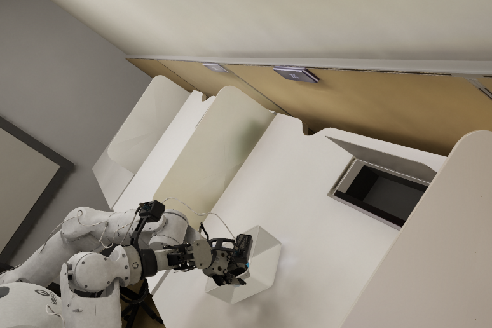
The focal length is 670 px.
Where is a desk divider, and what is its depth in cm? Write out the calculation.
Location: (220, 128)
Edge pixels: (188, 139), (236, 172)
Size in the image = sqrt((236 - 188)^2 + (172 - 139)^2) = 58 px
Actual size: about 21.5 cm
Depth = focal length * actual size / size in the image = 670 * 21.5 / 58 = 248.4 cm
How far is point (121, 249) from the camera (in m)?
1.32
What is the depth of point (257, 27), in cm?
175.9
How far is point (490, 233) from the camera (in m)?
1.05
